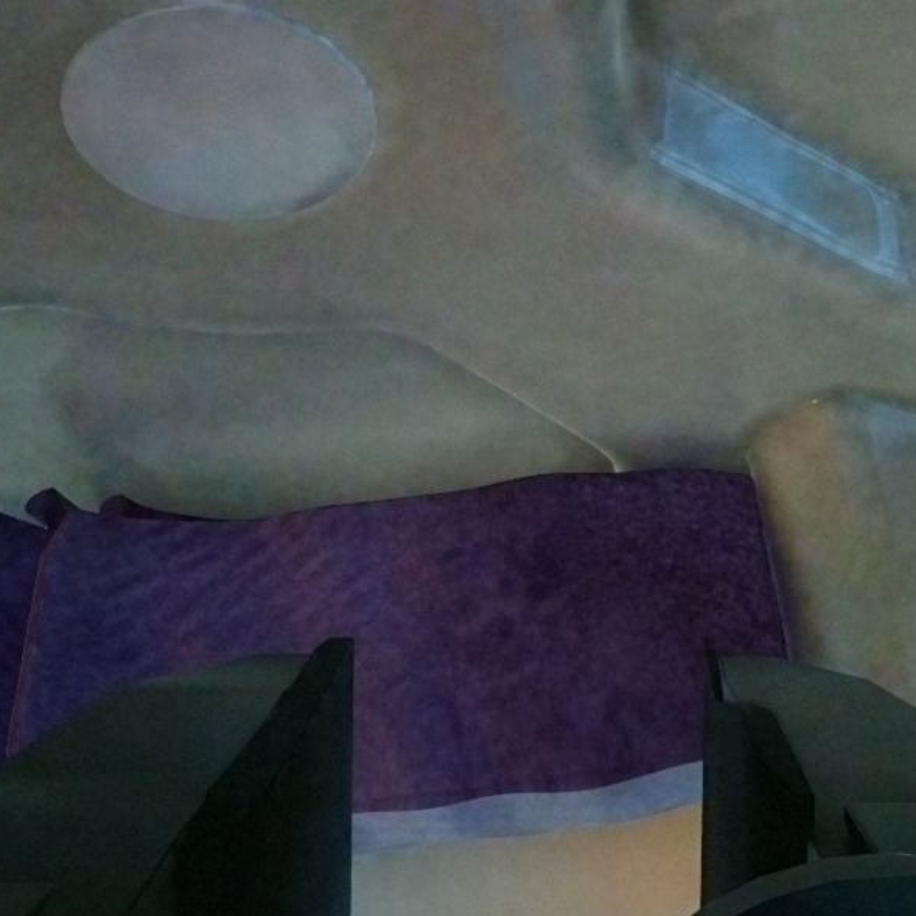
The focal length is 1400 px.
gripper-frame up/down to point x=420, y=423 ... Up by 23 mm
side shift to align with point x=420, y=423 ... Left by 20 mm
end effector to point x=420, y=423 axial ... 101 mm
